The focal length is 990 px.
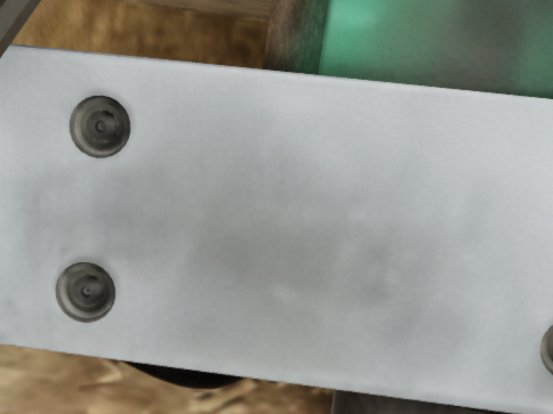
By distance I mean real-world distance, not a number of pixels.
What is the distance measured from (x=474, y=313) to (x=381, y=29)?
0.074 metres

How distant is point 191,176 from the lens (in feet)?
0.804

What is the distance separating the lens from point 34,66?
245 mm

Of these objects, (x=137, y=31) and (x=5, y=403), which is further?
(x=137, y=31)

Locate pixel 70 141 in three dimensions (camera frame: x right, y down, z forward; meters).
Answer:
(-0.052, -0.016, 0.246)

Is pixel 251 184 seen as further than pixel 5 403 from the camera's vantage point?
No

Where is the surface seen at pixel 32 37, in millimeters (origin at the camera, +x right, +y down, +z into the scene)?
(-107, -75, 430)

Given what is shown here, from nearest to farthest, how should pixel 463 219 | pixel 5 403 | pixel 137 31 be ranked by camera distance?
pixel 463 219 → pixel 5 403 → pixel 137 31

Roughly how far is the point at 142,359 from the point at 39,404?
8.2cm

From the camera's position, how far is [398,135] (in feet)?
0.785

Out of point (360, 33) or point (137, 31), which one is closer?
point (360, 33)

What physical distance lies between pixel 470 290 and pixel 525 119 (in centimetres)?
4.3

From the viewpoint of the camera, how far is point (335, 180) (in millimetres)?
242

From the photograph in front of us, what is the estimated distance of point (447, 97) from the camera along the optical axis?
9.34 inches

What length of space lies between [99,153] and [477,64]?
0.322ft

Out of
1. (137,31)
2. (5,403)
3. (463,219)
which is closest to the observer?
(463,219)

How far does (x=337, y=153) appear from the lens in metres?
0.241

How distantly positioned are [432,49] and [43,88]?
0.322 feet

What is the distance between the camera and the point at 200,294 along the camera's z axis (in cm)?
24.9

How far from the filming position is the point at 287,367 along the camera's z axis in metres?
0.250

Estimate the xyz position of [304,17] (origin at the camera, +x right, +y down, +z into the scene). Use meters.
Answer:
(0.007, -0.051, 0.263)

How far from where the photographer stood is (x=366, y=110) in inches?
9.42

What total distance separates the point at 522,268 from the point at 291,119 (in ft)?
0.218
